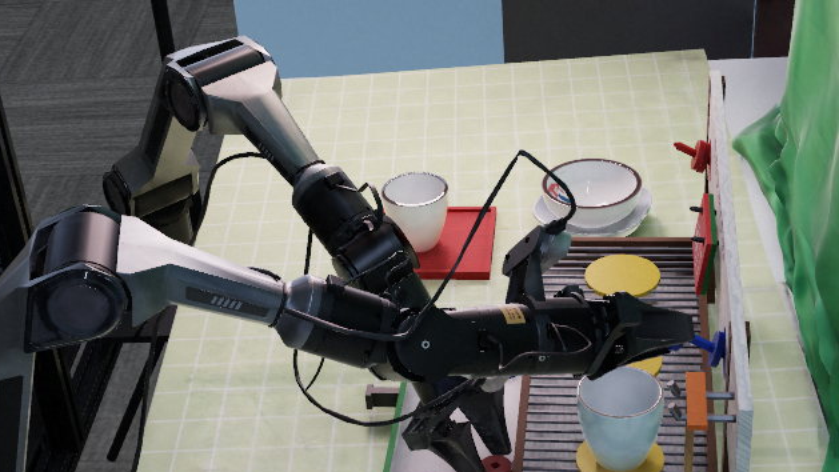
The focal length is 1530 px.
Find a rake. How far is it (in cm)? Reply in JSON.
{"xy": [695, 423], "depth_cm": 108.9}
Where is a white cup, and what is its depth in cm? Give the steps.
Pixel: (624, 408)
Edge pixels: (579, 418), (661, 418)
Size in the image = 661 - 579 = 82 px
Actual size: about 6.8 cm
Depth = focal length * actual size / size in the image = 1530 * 6.8 / 82 = 126.9 cm
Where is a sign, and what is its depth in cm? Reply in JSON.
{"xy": [708, 220], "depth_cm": 134.2}
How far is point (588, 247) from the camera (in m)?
1.615
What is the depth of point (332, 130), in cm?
203.7
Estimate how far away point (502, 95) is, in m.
2.068
